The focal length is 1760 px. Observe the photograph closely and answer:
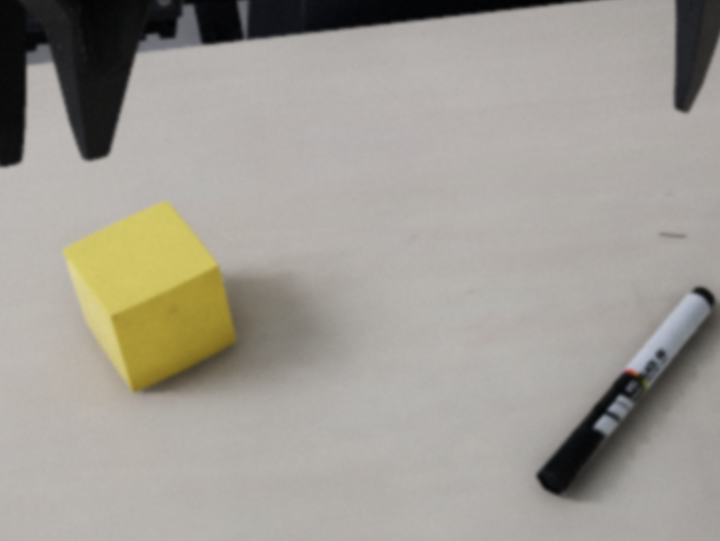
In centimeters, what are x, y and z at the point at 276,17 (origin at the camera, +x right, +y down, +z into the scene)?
(-9.3, -28.0, 194.1)

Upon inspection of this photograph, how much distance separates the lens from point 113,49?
0.661 m

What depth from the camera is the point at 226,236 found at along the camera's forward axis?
0.987 meters

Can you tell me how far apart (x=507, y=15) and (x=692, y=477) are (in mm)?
372

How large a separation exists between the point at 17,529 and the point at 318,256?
22.1cm

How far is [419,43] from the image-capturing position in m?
1.088

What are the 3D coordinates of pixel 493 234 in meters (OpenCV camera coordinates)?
(0.073, -0.020, 0.965)

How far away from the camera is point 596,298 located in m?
0.924

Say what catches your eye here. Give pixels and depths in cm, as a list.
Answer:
- yellow cube [169, 326]: 89.5 cm

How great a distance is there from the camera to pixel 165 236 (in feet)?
2.973

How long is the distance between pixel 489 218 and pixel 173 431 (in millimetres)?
214

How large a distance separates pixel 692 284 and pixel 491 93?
0.193m

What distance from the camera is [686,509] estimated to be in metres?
0.826

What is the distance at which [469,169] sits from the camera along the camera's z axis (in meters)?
1.003

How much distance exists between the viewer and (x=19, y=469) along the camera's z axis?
88.7cm
